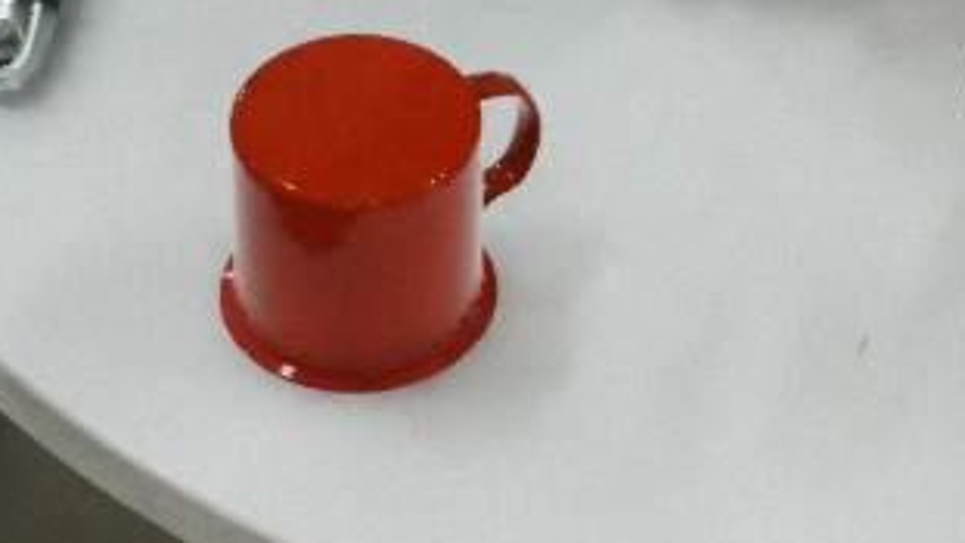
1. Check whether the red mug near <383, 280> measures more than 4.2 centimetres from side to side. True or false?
true
